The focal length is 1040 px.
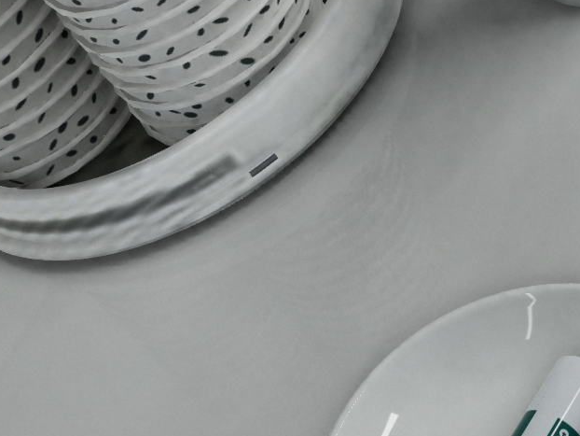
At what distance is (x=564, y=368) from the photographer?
0.26m

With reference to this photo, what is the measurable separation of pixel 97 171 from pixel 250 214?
7.7cm

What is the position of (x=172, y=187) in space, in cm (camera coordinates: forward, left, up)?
(39.0, 4.3, 1.1)

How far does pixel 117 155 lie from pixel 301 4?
0.324ft

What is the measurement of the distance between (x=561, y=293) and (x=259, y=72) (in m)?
0.16

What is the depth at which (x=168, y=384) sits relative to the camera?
0.36 m

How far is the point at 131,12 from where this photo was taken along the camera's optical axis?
0.37 metres

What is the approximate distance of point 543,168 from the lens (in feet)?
1.13

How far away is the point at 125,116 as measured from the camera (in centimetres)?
44.3

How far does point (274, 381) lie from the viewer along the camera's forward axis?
336 mm

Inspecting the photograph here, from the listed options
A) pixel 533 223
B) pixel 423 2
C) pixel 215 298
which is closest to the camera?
pixel 533 223

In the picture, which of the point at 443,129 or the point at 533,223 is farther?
the point at 443,129

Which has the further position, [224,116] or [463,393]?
[224,116]

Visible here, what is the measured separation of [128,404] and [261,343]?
5.1 centimetres

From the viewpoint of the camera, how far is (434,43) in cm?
41.0

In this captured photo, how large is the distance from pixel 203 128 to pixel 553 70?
128 millimetres

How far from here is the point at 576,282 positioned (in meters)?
0.31

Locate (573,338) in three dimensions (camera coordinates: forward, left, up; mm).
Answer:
(283, -78, -33)

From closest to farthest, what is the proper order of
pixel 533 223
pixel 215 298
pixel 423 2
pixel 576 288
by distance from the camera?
pixel 576 288
pixel 533 223
pixel 215 298
pixel 423 2

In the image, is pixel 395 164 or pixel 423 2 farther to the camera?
pixel 423 2

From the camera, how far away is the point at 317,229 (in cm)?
37.2

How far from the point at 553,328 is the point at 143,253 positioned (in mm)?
177

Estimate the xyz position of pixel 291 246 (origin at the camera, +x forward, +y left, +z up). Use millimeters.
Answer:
(372, -1, -10)
